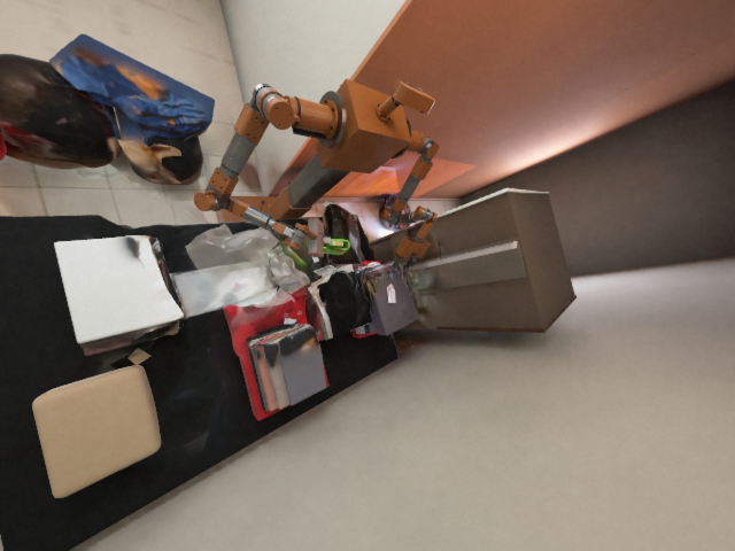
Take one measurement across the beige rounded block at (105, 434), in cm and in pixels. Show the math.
Real size ~ 30.3 cm
Opposite edges: (80, 381), (122, 469)
Apparent size = sqrt((122 - 80)**2 + (469 - 381)**2) = 98 px
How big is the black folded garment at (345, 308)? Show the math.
Real size ~ 29.6 cm
Opposite edges: (332, 275), (354, 328)
Apparent size = sqrt((354 - 332)**2 + (328 - 275)**2) = 57 px
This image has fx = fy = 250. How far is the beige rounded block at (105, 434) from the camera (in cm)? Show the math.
Depth = focal length * real size / apparent size = 250 * 30.3 / 98 = 77.3 cm
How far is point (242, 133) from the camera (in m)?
0.767
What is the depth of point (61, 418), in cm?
71.3
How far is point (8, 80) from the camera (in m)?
1.191
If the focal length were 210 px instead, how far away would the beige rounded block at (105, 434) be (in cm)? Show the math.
Depth = focal length * real size / apparent size = 210 * 30.3 / 98 = 64.9 cm
